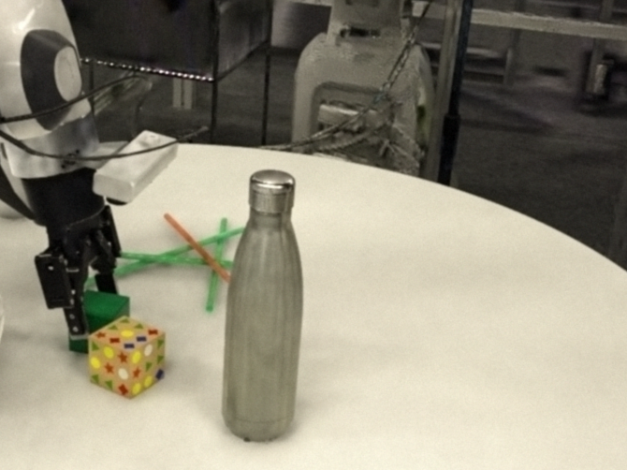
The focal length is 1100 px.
Measured from the camera, the grey metal bottle @ <252, 288> is 950 millimetres away.
From the lens, the patterned cube is about 1057 millimetres away.
The width across the patterned cube works out to 75 millimetres.
The width of the grey metal bottle @ <252, 288> is 69 millimetres.
The grey metal bottle @ <252, 288> lies at a distance from the patterned cube @ <122, 353> of about 178 millimetres.
